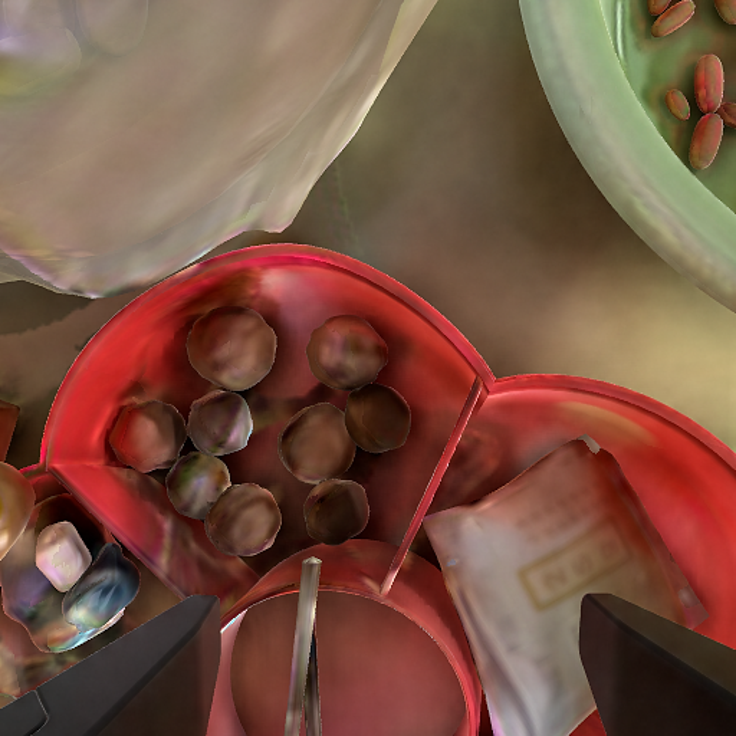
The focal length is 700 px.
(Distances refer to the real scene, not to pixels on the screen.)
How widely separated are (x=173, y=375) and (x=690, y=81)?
0.205 meters

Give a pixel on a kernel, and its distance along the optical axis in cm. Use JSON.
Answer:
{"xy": [705, 78], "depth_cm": 22.6}

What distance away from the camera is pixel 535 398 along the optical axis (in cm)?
22.4

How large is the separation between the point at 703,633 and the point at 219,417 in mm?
175

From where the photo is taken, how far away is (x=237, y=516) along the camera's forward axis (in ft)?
0.757

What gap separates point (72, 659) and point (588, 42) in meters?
0.270

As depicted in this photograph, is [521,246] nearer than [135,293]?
Yes

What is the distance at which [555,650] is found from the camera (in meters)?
0.204

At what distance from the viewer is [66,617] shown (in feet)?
0.718

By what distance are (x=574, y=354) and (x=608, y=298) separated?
0.89 inches

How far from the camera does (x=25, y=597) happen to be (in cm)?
23.6

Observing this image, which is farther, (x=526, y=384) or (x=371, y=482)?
(x=371, y=482)

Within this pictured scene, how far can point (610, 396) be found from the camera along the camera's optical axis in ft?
0.623

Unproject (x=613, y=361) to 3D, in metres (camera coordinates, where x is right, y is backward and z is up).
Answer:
(0.085, -0.241, 0.002)

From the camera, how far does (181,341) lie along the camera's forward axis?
0.242 m

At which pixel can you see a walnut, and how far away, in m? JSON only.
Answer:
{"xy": [210, 434], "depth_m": 0.234}

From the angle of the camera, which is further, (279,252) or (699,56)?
(699,56)

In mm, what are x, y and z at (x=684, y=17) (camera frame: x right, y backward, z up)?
(104, -229, 115)

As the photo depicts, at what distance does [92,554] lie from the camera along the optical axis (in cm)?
23.9
